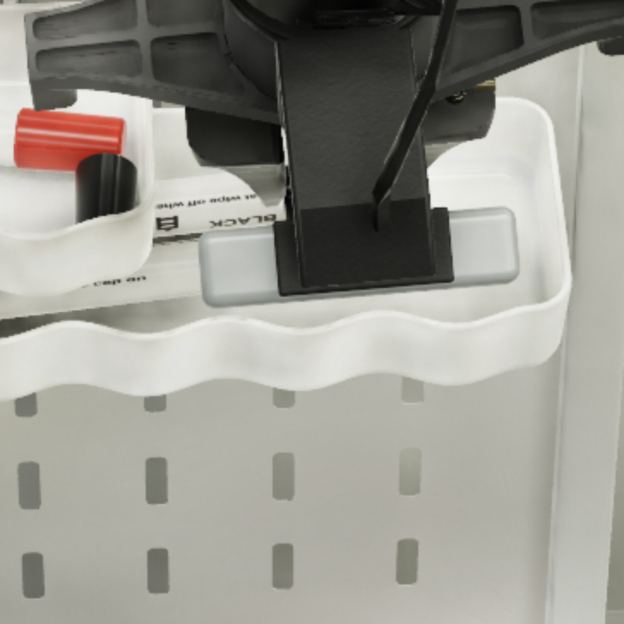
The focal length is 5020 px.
[request] i need the depth for the spot at pixel 343,386
Roughly is fine.
[reply] ~1.5 meters
[request] hey which is further back, the spot at pixel 43,47 or the spot at pixel 360,578
[reply] The spot at pixel 360,578
[request] Camera-to-spot at pixel 165,366 range? Roughly is fine.
[reply] ~1.4 meters
[request] Looking at this photo, what's the depth of the spot at pixel 561,503? Roughly is fine.
[reply] ~1.6 meters
[request] How far from the camera would you say the spot at pixel 525,76 is? Roughly is fine.
[reply] ~1.5 meters
